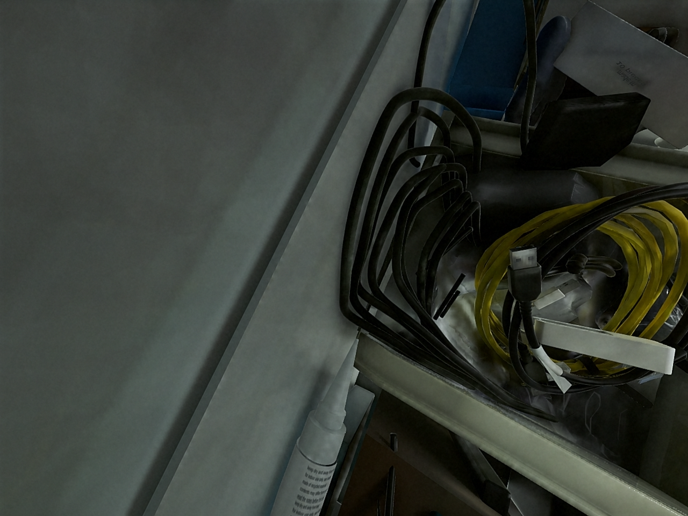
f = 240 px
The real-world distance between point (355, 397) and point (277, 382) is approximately 19.3 centimeters.
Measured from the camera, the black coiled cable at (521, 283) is 14.4 centimeters away.
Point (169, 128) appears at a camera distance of 4.0 centimeters.
